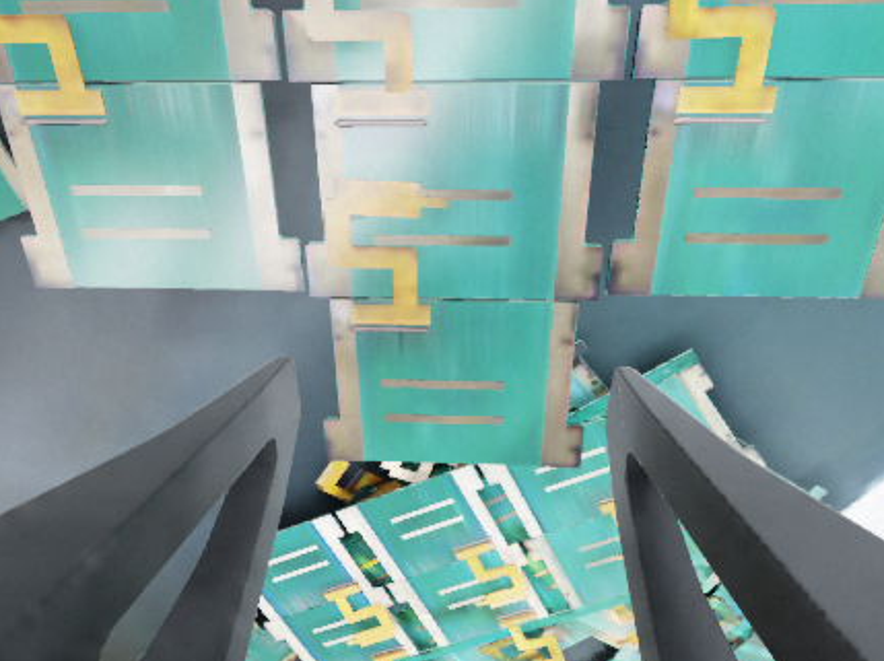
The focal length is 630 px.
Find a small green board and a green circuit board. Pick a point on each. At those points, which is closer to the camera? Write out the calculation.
Small green board: at (394, 359), depth: about 12.3 cm
Green circuit board: at (464, 540), depth: about 22.6 cm
Compare the depths: 12.3 < 22.6
Closer to the camera: small green board
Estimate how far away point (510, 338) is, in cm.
11.9
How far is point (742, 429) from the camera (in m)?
0.223
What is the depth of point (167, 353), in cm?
21.7
